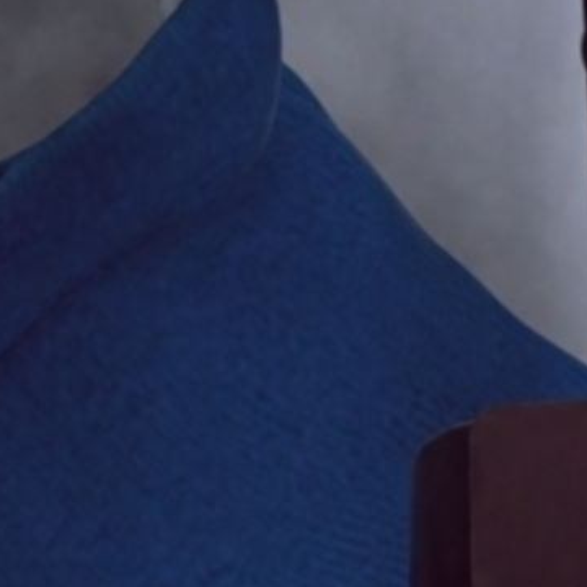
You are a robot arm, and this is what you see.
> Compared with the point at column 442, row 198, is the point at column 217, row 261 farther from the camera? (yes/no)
No.
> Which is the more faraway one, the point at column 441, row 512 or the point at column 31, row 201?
The point at column 31, row 201.
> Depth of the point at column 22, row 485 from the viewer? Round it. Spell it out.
Six inches.
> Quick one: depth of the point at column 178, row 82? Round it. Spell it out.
Six inches.
